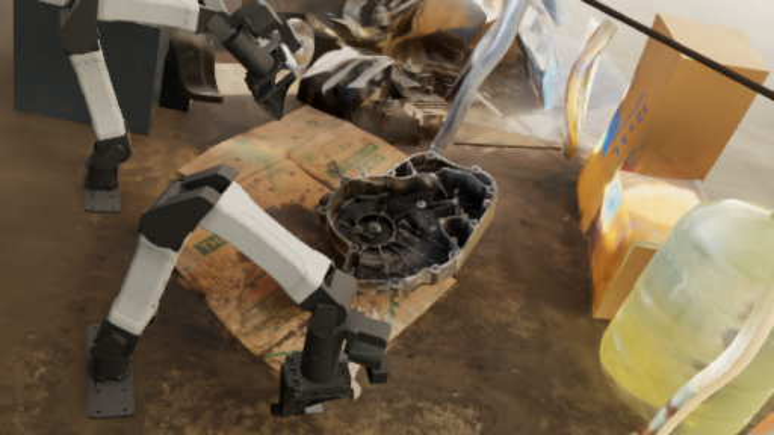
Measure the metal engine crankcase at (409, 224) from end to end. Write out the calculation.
Real span ≈ 37.5 cm
Edges: (335, 246), (497, 198)
Span in pixels = √((497 − 335)² + (246 − 198)²) = 169 px
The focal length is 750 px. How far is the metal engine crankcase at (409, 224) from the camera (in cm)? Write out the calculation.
Depth = focal length × real span ÷ span in pixels = 750 × 37.5 ÷ 169 = 166.4 cm
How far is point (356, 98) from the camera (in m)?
1.995
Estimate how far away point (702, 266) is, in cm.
136.1
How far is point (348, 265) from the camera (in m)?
1.537
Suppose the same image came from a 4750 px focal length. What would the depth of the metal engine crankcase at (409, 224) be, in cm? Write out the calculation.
Depth = focal length × real span ÷ span in pixels = 4750 × 37.5 ÷ 169 = 1054.0 cm
